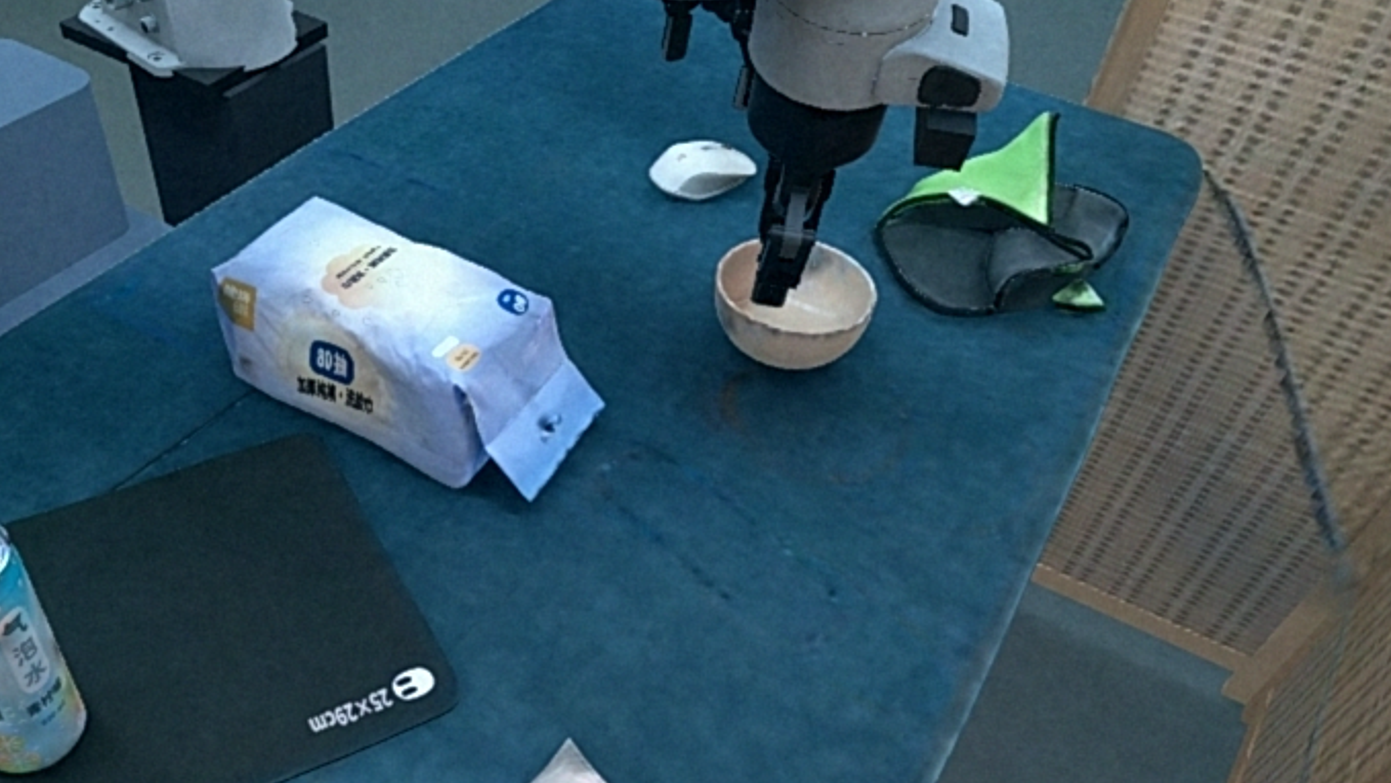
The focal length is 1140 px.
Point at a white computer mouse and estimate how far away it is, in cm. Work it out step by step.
Location: (683, 167)
Edges: (651, 170), (755, 170)
Size in pixels = 755 - 651 = 104 px
Real size ≈ 9.6 cm
Distance from the camera = focal length * real size / size in pixels = 1140 * 9.6 / 104 = 105.2 cm
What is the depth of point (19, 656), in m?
0.54
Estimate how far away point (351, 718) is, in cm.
63.6
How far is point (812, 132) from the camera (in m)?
0.61
